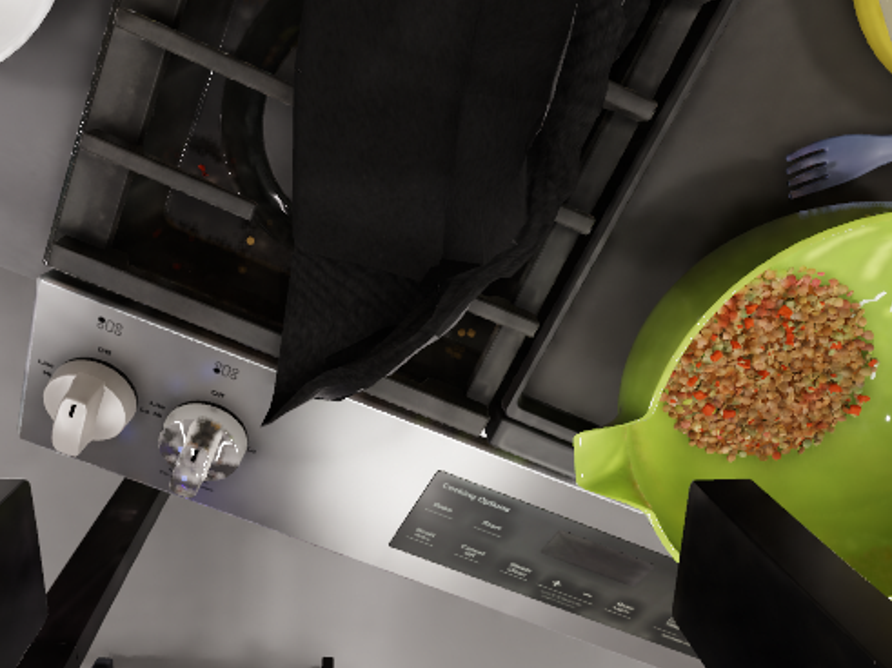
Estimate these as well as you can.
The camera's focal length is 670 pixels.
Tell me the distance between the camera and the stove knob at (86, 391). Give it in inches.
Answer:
14.6 in
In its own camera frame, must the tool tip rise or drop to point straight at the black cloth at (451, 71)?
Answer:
up
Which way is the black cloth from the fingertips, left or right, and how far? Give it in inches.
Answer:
right 1.5 in
